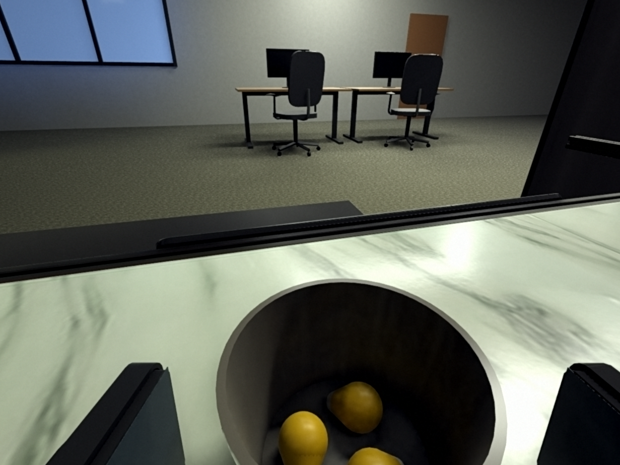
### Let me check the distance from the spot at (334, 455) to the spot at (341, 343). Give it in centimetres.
3.2

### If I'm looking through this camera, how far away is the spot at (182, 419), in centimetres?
10.2

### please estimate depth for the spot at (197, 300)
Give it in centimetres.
15.6

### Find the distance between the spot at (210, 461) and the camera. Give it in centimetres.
9.0

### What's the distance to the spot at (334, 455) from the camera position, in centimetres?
8.8

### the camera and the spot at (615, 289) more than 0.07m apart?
Yep

